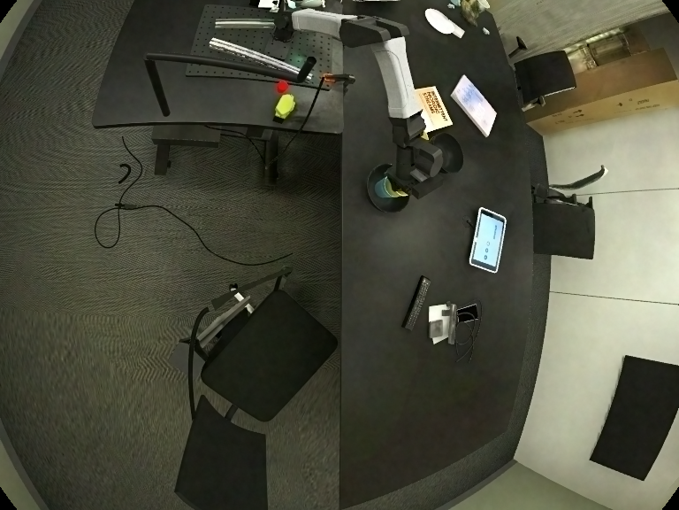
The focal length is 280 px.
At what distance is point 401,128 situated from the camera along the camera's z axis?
589 millimetres

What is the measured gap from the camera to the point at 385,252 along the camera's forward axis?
0.99 m

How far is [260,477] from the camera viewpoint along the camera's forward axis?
0.83 meters

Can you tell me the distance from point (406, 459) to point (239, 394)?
83.4cm

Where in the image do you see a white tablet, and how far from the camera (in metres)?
[490, 225], 1.141 metres

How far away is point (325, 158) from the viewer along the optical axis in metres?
1.66

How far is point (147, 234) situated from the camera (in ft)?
4.18

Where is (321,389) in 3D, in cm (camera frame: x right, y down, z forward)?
(-11.7, 86.3, 168.4)

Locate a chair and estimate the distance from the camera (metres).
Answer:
[541, 97], 1.574 metres

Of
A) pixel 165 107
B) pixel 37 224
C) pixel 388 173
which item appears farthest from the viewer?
pixel 37 224

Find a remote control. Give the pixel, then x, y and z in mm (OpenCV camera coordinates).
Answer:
(414, 304), at (278, 183, 1020)

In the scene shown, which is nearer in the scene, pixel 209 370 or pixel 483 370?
pixel 209 370

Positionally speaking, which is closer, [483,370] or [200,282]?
[483,370]

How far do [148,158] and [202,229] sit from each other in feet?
1.74

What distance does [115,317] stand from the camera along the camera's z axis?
1.20 metres

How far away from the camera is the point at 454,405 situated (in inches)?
46.37

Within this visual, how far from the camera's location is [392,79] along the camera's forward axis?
0.52 metres

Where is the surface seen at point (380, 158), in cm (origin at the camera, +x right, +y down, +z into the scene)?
(14.8, -34.9, 97.3)

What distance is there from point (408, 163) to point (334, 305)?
1183 millimetres

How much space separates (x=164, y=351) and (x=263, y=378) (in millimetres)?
685
